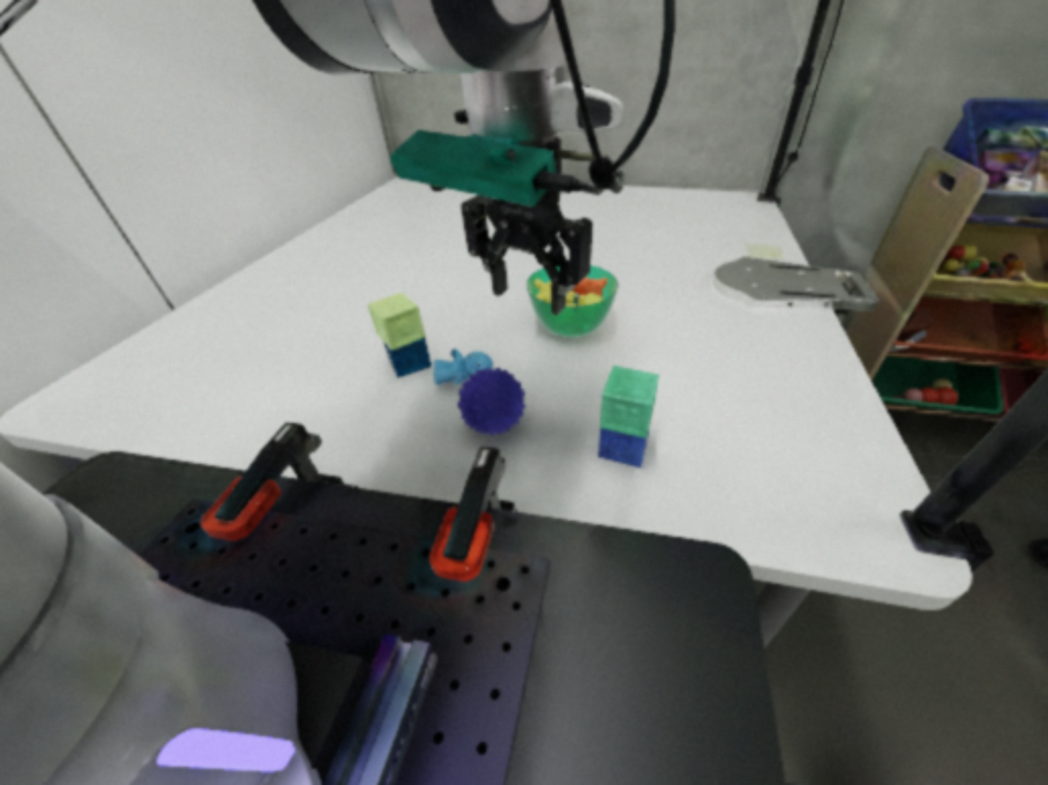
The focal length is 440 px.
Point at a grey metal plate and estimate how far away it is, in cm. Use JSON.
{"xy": [788, 285], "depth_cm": 83.1}
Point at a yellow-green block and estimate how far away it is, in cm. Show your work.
Location: (393, 326)
Edge pixels: (389, 297), (405, 345)
Apparent size = √((405 - 389)² + (345 - 297)²) = 51 px
True size ≈ 7.5 cm
Distance from the camera = focal length · true size / apparent size = 440 · 7.5 / 51 = 64.7 cm
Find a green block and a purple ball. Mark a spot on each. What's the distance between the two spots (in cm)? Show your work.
Green block: pixel (639, 385), depth ≈ 48.4 cm
Purple ball: pixel (505, 397), depth ≈ 52.3 cm
Offset across the image ≈ 15.3 cm
Depth offset = 52.3 - 48.4 = 3.9 cm
Straight-line distance = √(offset across the image² + depth offset²) = √(15.3² + 3.9²) = 15.8 cm
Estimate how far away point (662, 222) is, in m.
1.141
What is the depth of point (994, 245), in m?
1.247
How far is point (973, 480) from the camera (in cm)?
39.6
